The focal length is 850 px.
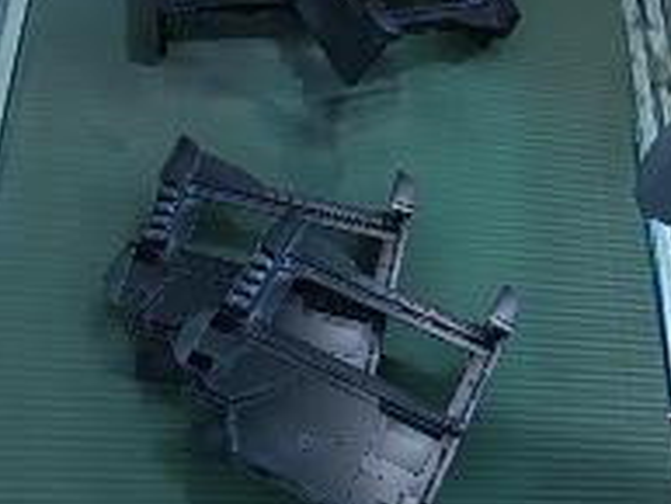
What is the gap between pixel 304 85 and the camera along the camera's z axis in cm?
71.1

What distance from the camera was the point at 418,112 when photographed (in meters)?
0.708

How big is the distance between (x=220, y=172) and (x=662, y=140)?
31.9 cm

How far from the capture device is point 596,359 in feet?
2.008

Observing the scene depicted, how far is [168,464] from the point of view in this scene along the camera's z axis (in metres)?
0.561

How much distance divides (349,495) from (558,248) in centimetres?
27.6

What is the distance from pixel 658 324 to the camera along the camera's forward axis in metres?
0.629

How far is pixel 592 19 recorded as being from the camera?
2.547 feet

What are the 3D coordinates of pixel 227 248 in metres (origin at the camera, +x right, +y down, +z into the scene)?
(-0.075, -0.001, 0.637)

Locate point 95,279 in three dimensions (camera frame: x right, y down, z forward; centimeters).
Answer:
(-16.3, 2.1, 61.9)

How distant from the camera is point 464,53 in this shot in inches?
29.20

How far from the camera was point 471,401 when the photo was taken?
1.666 feet
